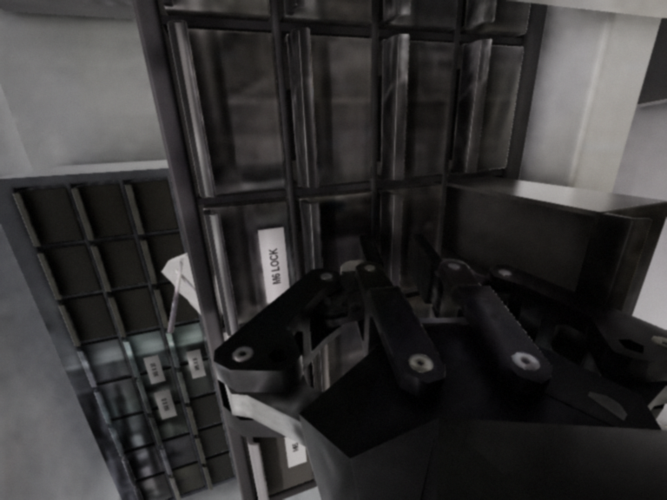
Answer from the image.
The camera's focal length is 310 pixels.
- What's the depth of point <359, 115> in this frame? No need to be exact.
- 0.15 metres
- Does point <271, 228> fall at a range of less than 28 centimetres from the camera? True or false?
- true
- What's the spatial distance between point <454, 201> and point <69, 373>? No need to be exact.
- 0.46 metres
